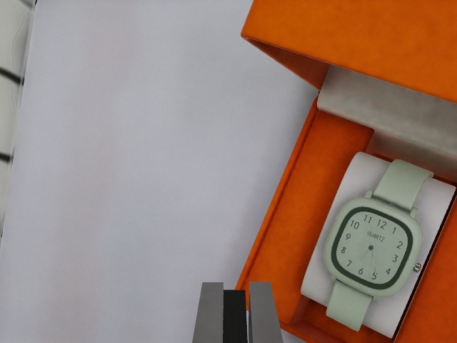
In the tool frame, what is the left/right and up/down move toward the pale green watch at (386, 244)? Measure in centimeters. right 6.0, down 4.4
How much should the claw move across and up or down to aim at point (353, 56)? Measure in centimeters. right 3.1, up 3.8
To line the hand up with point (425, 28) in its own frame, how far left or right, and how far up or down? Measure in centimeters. right 4.7, up 4.6
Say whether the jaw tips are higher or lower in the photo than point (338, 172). lower
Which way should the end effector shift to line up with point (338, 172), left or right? right
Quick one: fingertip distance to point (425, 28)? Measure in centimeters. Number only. 8.4
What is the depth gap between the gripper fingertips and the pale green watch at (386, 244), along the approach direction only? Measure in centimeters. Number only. 9.5
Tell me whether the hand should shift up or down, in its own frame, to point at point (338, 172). down
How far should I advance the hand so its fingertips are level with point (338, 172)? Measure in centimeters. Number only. 13.9
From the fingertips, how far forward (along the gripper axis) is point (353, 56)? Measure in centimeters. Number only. 5.5
